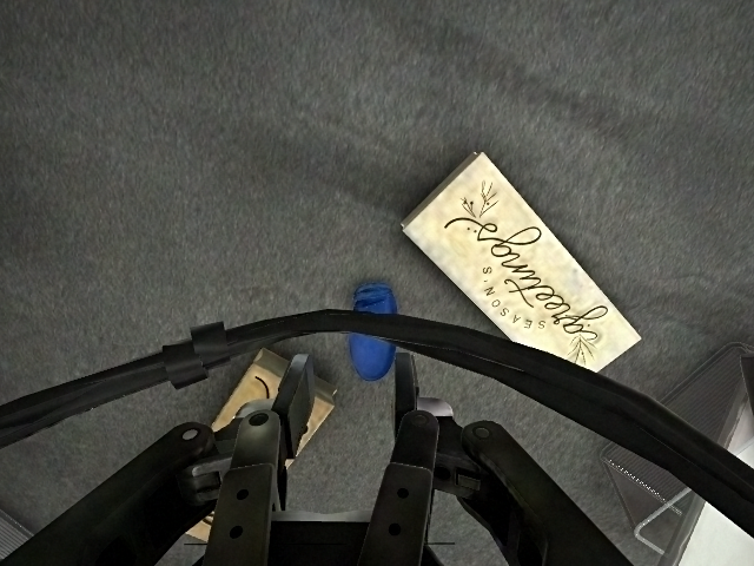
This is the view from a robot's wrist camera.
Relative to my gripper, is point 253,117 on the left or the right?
left
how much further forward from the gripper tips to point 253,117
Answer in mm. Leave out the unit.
63
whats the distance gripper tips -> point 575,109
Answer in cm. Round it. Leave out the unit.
17
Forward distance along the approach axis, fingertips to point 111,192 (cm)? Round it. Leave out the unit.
6
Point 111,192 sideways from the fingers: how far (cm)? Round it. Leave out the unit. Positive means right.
-13
